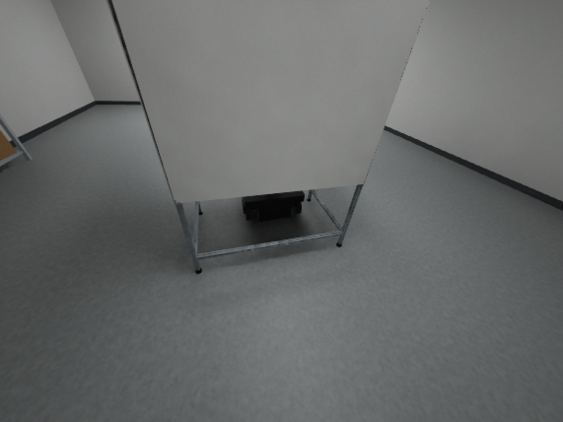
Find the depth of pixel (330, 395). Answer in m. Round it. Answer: Depth: 1.0 m.
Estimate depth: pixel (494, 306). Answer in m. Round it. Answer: The depth is 1.5 m.
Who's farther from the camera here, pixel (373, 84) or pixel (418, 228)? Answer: Pixel (418, 228), it's more distant.
